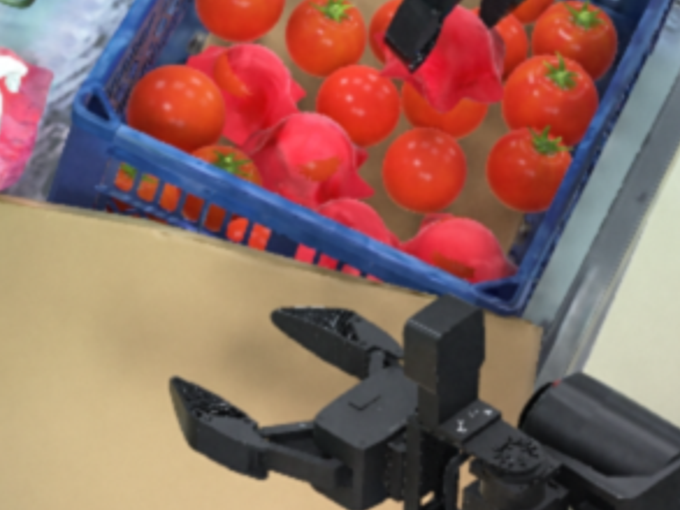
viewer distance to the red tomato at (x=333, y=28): 442 cm.
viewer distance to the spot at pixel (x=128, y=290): 412 cm.
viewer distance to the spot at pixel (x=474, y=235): 431 cm.
